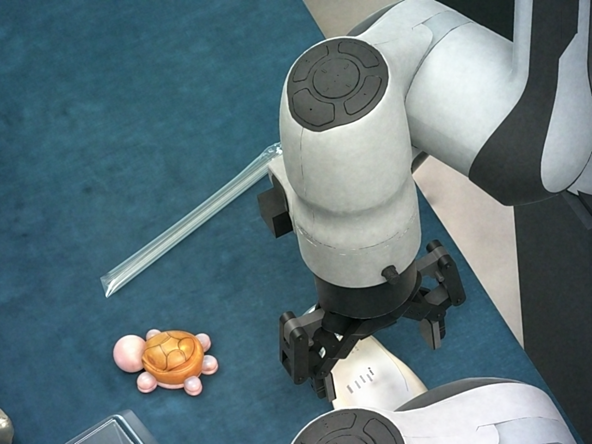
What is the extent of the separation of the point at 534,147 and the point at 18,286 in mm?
597

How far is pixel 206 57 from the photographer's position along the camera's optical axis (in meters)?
2.080

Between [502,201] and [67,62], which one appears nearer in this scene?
[502,201]

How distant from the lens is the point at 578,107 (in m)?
1.521

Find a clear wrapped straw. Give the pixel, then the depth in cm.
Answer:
[256, 173], 197.6 cm

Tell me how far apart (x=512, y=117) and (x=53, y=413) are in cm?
53.9

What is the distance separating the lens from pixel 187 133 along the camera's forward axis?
2.027 meters

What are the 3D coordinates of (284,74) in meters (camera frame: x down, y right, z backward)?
(-0.133, -0.010, -2.056)

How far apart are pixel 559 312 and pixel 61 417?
500 mm

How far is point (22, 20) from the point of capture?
213.7 cm

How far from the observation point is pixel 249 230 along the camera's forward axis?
6.406 ft

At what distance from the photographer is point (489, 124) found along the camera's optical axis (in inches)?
59.81

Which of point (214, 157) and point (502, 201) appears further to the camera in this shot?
point (214, 157)

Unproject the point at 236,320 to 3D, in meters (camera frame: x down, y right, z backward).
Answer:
(0.082, -0.049, -1.896)

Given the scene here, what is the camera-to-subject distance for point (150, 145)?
2024mm

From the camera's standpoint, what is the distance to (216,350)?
74.01 inches

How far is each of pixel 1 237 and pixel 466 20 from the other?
57.1 cm

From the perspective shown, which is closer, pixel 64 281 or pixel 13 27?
pixel 64 281
